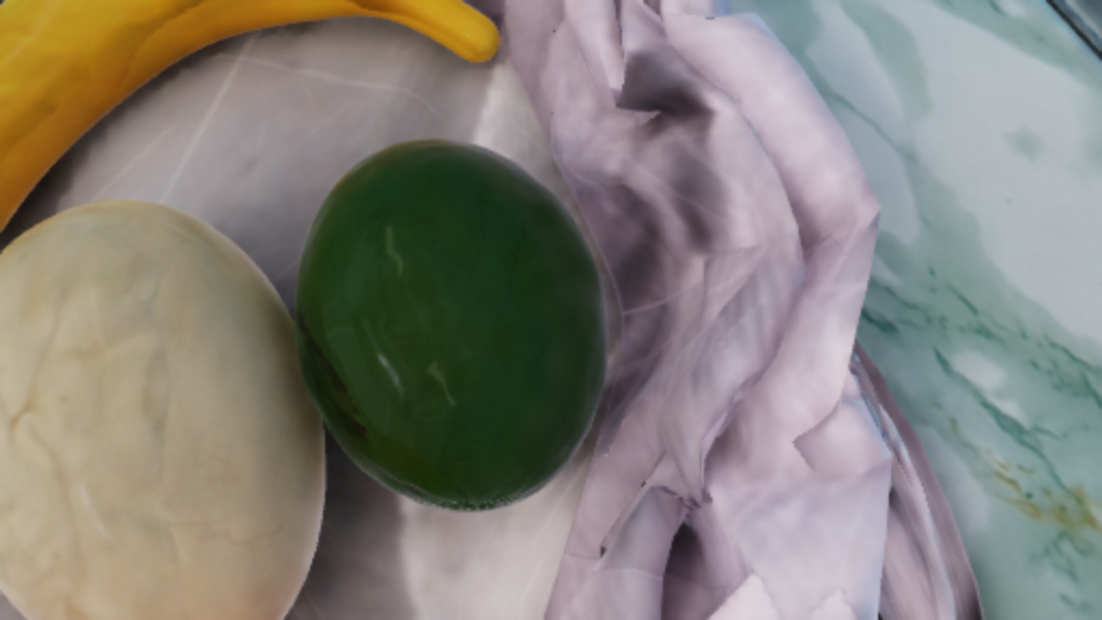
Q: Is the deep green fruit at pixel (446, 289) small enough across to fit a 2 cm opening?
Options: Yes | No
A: No
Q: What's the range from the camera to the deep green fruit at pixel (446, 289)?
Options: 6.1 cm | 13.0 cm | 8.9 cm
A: 13.0 cm
